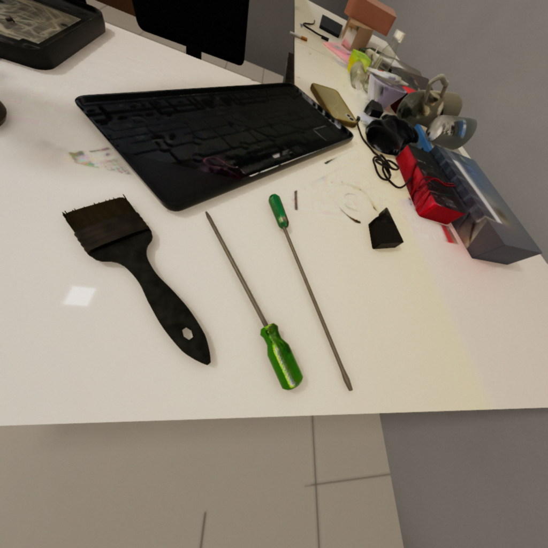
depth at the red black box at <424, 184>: 0.32 m
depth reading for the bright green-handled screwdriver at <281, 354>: 0.15 m
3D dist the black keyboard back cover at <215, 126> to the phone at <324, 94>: 0.34 m
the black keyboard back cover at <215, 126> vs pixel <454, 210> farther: pixel <454, 210>
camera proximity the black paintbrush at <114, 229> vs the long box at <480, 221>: the black paintbrush
